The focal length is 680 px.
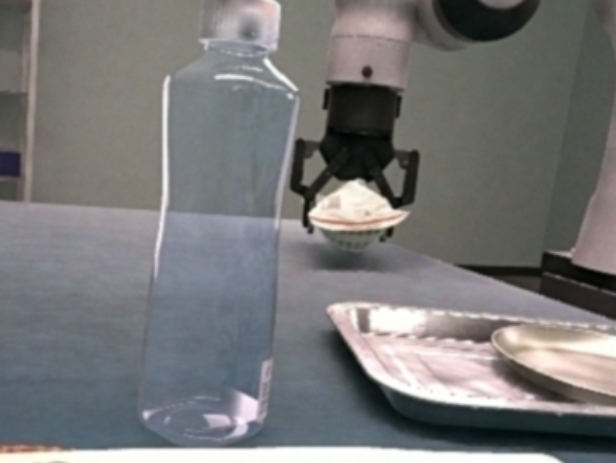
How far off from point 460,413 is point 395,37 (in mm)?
484

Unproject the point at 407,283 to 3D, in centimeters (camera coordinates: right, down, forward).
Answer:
(9.9, 5.2, 67.6)

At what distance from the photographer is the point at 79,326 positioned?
1.323ft

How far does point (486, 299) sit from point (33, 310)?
40.9 centimetres

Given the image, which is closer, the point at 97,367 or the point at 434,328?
the point at 97,367

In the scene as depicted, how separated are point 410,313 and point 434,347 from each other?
3.4 centimetres

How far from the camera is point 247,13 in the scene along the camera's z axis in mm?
253

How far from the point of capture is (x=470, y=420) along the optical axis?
319 mm

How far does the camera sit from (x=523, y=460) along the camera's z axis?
0.514 ft

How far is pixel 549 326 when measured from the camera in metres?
0.48

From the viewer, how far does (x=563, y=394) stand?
374 mm

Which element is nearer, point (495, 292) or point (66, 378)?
point (66, 378)

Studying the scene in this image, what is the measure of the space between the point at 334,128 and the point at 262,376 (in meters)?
0.49

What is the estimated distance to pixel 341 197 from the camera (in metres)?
0.70

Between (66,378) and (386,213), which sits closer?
(66,378)

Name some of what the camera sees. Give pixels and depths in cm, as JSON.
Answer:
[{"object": "clear water bottle", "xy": [200, 396], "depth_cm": 25.9}, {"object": "plate", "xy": [561, 370], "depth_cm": 42.7}]

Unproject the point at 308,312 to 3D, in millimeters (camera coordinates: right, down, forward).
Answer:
(0, 62, 510)

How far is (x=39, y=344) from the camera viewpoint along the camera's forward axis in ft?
1.19
